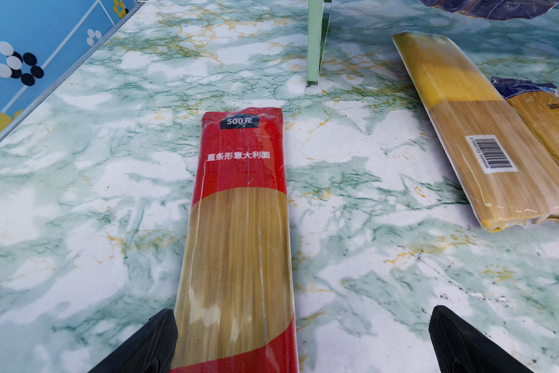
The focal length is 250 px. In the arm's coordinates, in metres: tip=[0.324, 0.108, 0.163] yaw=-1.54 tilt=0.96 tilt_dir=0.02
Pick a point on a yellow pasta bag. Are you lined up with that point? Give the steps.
Yellow pasta bag: at (472, 123)
Going straight down, the gripper lands at: (299, 329)
Offset right in the image ≈ 0.161 m
Offset up in the image ≈ 0.153 m
Image right, in the arm's axes = (cos(yaw), sin(yaw)) = (cos(-1.54), sin(-1.54)) = (0.031, -1.000)
Image up, in the arm's axes = (-sin(yaw), cos(yaw)) = (1.000, 0.031)
Move = offset right × image right + offset up × image up = 0.161 × (0.031, -1.000) + 0.153 × (1.000, 0.031) = (0.158, -0.156) m
Target = tip + move = (0.324, 0.108) + (0.158, -0.156) = (0.482, -0.048) m
Distance to move = √(0.158² + (-0.156)²) = 0.222 m
Lined up (within 0.02 m)? 0.222 ≥ 0.02, so no
